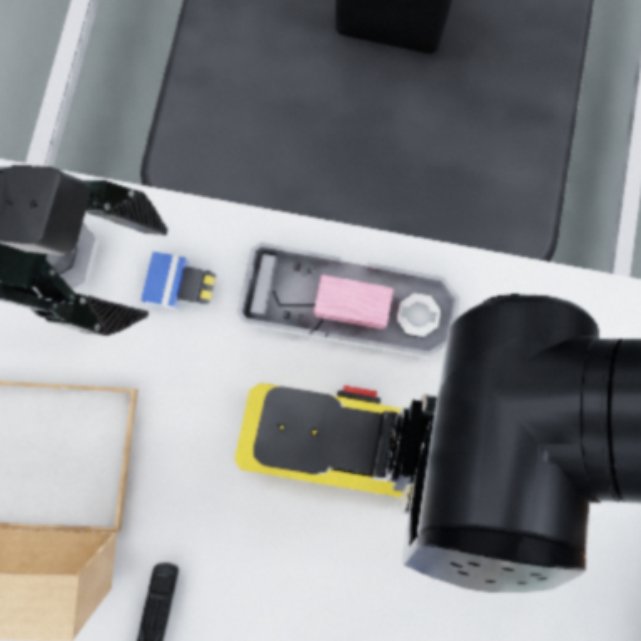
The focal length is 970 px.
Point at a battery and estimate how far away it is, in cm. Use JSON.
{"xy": [184, 279], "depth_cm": 85.1}
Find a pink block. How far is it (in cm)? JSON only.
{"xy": [366, 304], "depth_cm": 84.8}
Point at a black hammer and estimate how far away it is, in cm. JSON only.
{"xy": [162, 595], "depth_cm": 79.5}
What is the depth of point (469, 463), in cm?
42.6
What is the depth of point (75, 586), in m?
0.687
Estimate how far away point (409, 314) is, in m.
0.890
